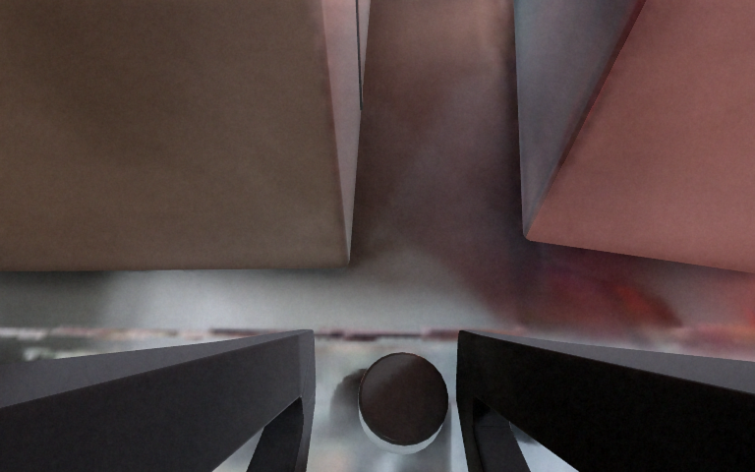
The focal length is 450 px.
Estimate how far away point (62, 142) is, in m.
0.072
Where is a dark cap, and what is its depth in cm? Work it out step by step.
Position in the image: (386, 411)
Endpoints: (403, 352), (403, 454)
Apparent size = 454 - 352 = 102 px
Real size ~ 1.8 cm
Depth = focal length * real size / apparent size = 450 * 1.8 / 102 = 7.9 cm
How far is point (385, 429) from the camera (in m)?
0.080
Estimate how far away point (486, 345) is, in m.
0.064
